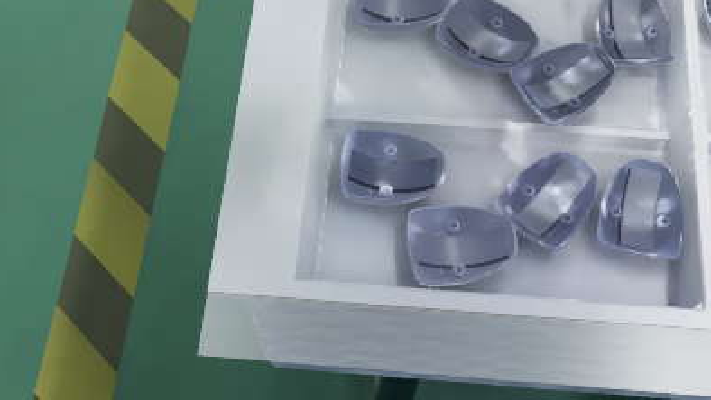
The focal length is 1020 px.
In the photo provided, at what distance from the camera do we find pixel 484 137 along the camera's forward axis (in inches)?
17.90

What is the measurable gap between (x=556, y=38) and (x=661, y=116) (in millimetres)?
61

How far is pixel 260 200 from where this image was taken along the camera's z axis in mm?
417

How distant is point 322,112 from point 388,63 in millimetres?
45

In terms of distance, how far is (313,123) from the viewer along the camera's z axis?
1.420 feet

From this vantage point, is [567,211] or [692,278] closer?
[692,278]

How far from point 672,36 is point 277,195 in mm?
195

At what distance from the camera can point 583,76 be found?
46.1cm

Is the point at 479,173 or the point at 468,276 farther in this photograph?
the point at 479,173

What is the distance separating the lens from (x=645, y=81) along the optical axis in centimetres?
46.9

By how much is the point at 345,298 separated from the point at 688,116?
166mm

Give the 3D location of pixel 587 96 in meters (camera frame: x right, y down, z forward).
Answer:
(0.105, -0.047, 0.462)

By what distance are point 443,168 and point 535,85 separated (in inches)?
2.49

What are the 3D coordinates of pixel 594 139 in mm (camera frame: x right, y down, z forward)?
(106, -27, 451)

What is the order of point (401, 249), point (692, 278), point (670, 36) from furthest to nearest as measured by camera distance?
point (670, 36) → point (401, 249) → point (692, 278)

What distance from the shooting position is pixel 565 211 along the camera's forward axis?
43.5cm

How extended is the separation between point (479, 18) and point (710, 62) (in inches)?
4.26

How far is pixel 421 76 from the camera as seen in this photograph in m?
0.473

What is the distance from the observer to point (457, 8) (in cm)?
47.4

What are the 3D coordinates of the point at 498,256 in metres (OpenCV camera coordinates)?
(0.059, 0.023, 0.420)

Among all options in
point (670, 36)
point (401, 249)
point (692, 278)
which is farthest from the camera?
point (670, 36)

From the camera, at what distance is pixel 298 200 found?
0.416 meters
